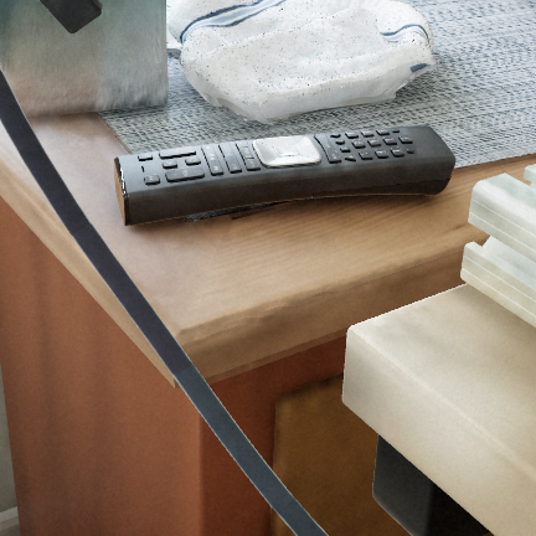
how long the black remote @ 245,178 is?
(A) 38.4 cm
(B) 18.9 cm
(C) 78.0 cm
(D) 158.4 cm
B

